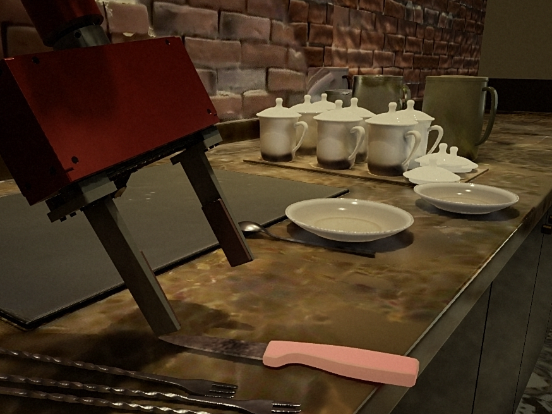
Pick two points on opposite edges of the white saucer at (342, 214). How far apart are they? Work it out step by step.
Physical size ≈ 15.1 cm
Opposite edges: (288, 217), (412, 223)
Apparent size = sqrt((412 - 288)^2 + (223 - 217)^2) = 124 px
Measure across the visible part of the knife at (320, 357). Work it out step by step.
Physical size ≈ 18.1 cm
Opposite edges: (167, 335), (418, 372)
Apparent size = sqrt((418 - 167)^2 + (372 - 335)^2) = 254 px
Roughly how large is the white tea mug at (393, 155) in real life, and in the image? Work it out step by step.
Physical size ≈ 9.8 cm
Opposite edges: (393, 176), (394, 125)
Apparent size = sqrt((394 - 393)^2 + (176 - 125)^2) = 51 px
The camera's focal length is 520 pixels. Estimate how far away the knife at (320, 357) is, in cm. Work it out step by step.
Distance from the camera = focal length * physical size / apparent size = 520 * 18.1 / 254 = 37.1 cm
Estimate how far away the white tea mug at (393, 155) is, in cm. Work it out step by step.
Distance from the camera = focal length * physical size / apparent size = 520 * 9.8 / 51 = 99.9 cm
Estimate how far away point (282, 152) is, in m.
1.11
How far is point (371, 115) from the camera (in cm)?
109.3
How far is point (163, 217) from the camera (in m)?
0.70
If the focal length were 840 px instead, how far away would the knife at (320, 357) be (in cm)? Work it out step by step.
Distance from the camera = focal length * physical size / apparent size = 840 * 18.1 / 254 = 59.9 cm
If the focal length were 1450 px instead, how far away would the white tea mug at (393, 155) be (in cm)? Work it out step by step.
Distance from the camera = focal length * physical size / apparent size = 1450 * 9.8 / 51 = 278.6 cm
